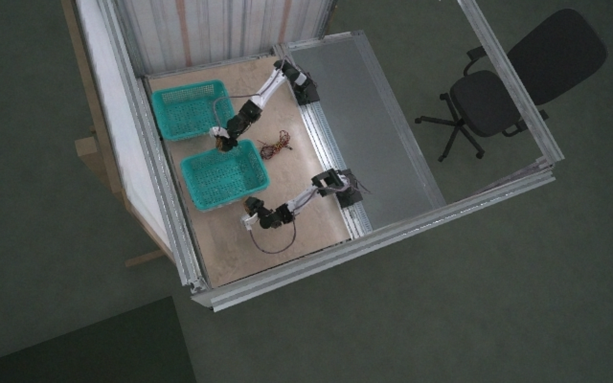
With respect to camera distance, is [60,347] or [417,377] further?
[417,377]

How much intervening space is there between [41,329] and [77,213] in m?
0.695

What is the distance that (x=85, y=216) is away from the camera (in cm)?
237.4

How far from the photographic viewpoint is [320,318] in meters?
2.481

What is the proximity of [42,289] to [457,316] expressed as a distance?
2.687 metres

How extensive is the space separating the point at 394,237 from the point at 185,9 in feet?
4.654

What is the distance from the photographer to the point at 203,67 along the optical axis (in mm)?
2070

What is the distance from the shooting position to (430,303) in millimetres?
2671

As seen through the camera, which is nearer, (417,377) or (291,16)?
(291,16)

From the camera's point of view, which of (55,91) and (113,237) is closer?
(113,237)

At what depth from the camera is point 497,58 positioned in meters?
1.115

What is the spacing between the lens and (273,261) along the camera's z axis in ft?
5.823

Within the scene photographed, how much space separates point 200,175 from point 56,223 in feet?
3.926

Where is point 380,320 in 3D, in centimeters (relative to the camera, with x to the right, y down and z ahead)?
(50.6, 87.8, 256.0)

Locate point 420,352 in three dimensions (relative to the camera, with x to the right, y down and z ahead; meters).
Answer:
(0.777, 1.095, 2.549)

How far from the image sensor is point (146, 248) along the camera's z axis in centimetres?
239.0

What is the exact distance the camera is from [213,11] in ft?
5.769

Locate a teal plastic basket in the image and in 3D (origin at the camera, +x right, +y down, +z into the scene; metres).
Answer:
(194,192), at (-0.502, 0.006, 1.691)
